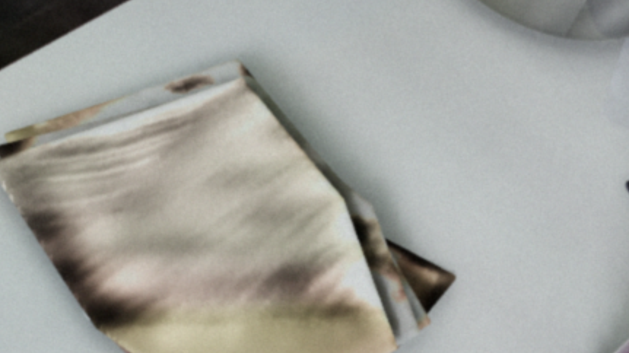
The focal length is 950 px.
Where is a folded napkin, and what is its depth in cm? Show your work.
Location: (219, 272)
Edge pixels: (92, 321), (320, 173)
Span in the image = sqrt((320 - 92)^2 + (321 - 173)^2) = 272 px
Actual span ≈ 10.9 cm
Depth = focal length * actual span / span in the image = 950 * 10.9 / 272 = 38.1 cm
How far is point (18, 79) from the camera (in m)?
0.436
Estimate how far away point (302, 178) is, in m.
0.398
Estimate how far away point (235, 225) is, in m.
0.386
